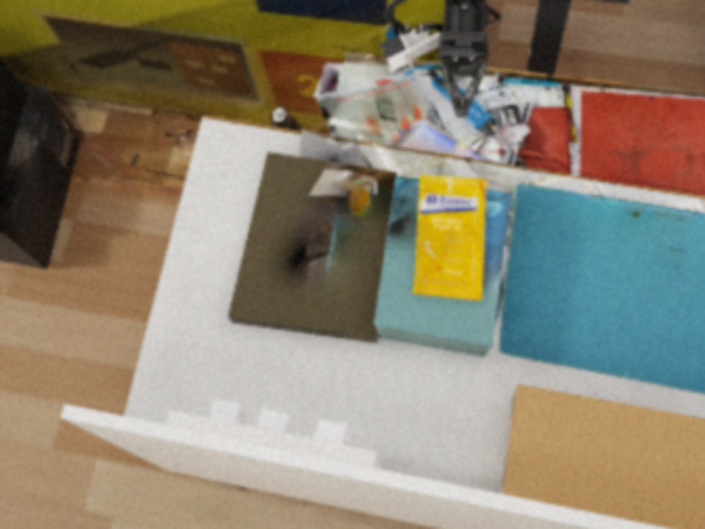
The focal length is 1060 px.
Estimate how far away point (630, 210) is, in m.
1.512
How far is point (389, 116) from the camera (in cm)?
165.8
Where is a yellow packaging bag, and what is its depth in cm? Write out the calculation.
Position in the image: (458, 276)
Edges: (447, 297), (453, 176)
Apparent span = √((453 − 447)² + (297 − 176)²) = 121 px
True span ≈ 16.9 cm
Depth = focal length × true span ÷ apparent span = 1060 × 16.9 ÷ 121 = 148.0 cm
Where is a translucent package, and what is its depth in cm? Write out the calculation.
Position in the image: (370, 114)
Edges: (327, 129), (427, 102)
Apparent span = √((427 − 327)² + (129 − 102)²) = 104 px
True span ≈ 16.3 cm
Depth = focal length × true span ÷ apparent span = 1060 × 16.3 ÷ 104 = 166.1 cm
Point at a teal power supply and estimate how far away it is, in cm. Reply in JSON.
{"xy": [439, 315], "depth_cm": 140.3}
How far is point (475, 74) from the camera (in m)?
1.428
